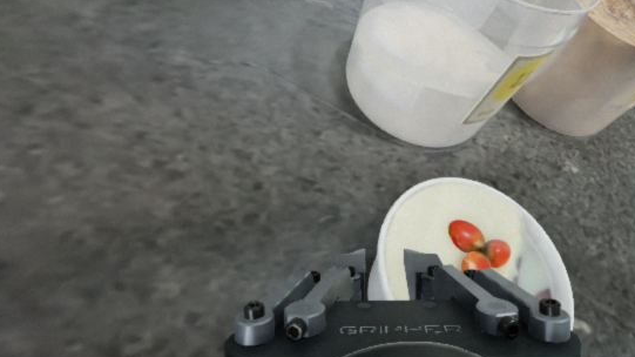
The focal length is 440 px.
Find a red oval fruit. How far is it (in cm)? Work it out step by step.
Position in the image: (458, 233)
Edges: (448, 228), (483, 245)
Span in the image = sqrt((483 - 448)**2 + (245 - 228)**2) = 39 px
Real span ~ 2.5 cm
Distance = focal length * real span / span in the image = 440 * 2.5 / 39 = 28.2 cm
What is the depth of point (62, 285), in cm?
26.2
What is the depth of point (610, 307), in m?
0.38
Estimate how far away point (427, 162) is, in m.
0.41
